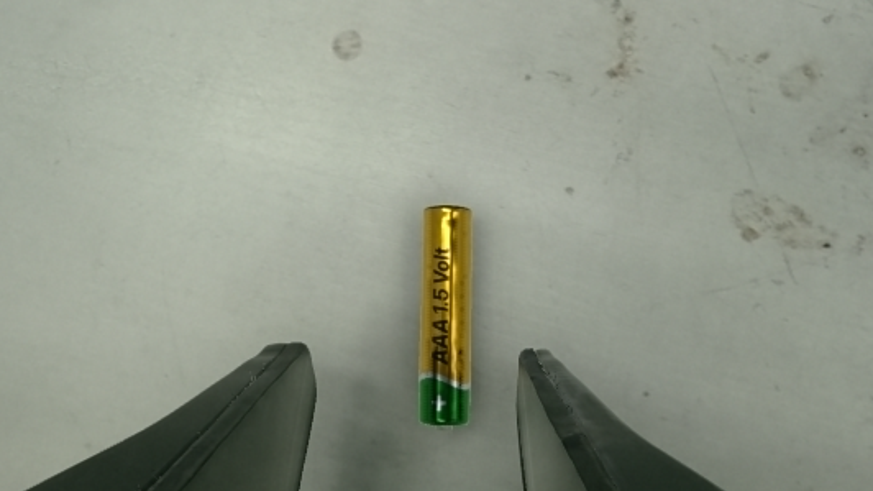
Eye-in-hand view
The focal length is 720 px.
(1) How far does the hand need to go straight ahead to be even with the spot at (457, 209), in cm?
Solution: About 3.6 cm, forward only.
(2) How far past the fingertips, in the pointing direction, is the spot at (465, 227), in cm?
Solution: Looks like 3.4 cm.
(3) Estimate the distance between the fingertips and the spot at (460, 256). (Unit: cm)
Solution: 3.2 cm in a straight line.
